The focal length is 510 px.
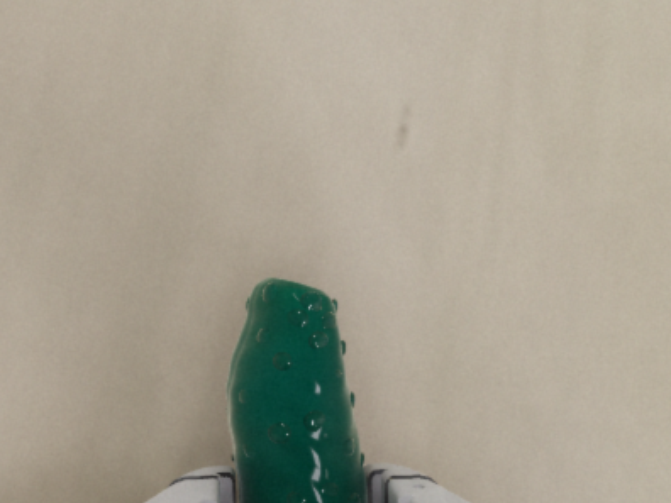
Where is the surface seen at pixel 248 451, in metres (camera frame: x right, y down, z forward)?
(-0.014, 0.030, 0.076)

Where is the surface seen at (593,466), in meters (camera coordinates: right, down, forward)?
(0.058, 0.050, 0.125)

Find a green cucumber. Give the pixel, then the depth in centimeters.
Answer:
(275, 381), 7.5 centimeters

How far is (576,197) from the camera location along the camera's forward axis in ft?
0.445

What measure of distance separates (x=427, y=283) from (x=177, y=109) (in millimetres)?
79

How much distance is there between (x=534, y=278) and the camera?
13.2cm

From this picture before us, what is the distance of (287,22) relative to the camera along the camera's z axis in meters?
0.139

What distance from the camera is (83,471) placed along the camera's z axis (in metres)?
0.117

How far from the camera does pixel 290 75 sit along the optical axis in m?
0.137

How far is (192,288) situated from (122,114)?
0.167 feet

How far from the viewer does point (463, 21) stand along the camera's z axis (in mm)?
142

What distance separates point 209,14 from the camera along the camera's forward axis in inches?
5.44

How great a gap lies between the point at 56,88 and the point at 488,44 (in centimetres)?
11.6

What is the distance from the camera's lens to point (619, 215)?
0.135 meters

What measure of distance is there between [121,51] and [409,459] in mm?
129
